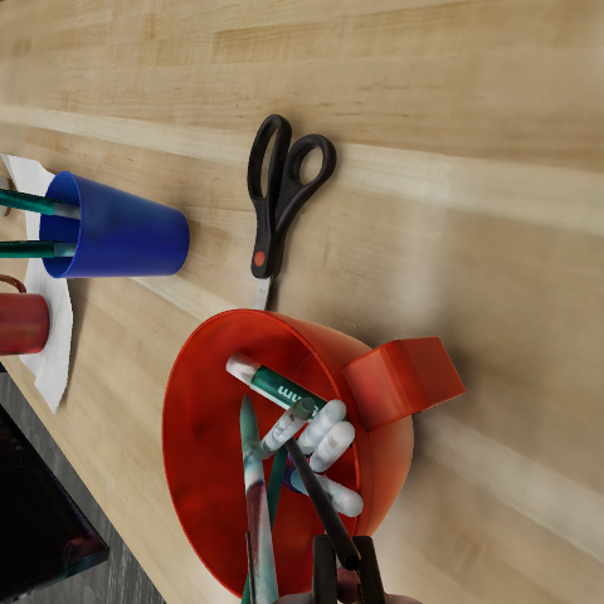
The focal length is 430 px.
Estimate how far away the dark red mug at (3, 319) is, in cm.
58.7
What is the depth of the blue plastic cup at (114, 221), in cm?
33.3
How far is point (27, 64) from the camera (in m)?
0.677
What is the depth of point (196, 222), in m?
0.375
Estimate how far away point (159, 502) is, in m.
0.399
